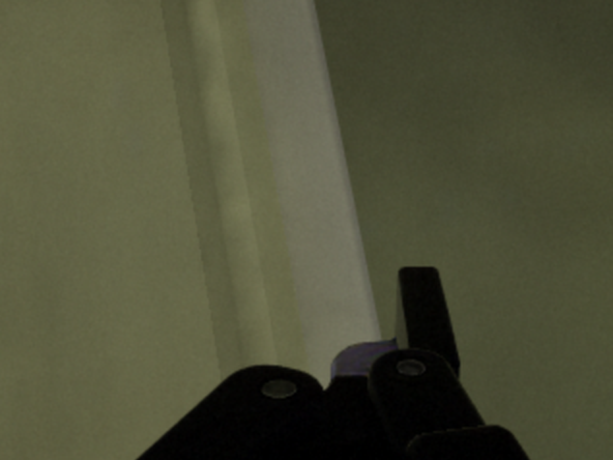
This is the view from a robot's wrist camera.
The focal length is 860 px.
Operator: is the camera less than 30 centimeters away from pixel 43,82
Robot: no
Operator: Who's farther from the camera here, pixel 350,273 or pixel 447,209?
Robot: Pixel 447,209 is deeper.
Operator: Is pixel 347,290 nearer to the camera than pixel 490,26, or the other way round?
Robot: The closer one is pixel 347,290.
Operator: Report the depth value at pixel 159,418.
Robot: That's 60.5 centimeters.
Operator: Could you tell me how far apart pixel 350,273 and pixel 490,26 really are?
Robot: roughly 46.8 centimeters
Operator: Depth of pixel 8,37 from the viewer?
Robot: Roughly 60.7 centimeters.
